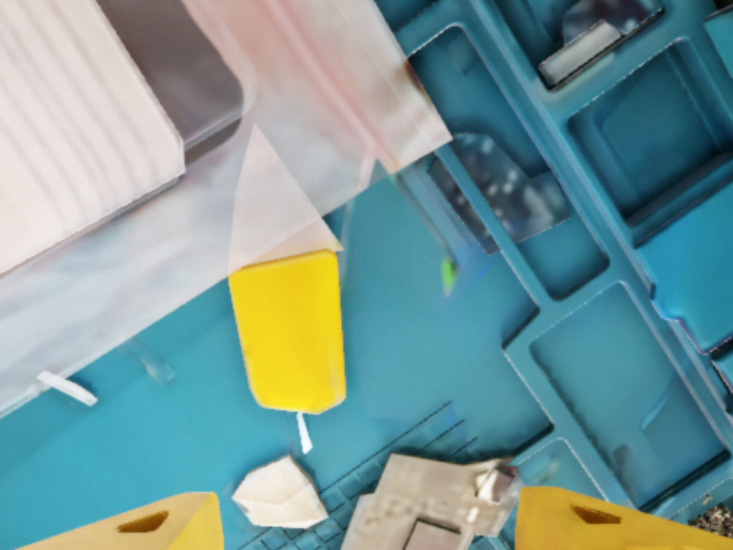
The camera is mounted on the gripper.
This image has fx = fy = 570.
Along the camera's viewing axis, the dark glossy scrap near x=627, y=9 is 14 cm out.
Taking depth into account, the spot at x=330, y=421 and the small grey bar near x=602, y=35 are 12 cm apart.
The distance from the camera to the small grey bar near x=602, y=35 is 14 cm.
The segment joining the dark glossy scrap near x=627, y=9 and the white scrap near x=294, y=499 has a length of 15 cm.
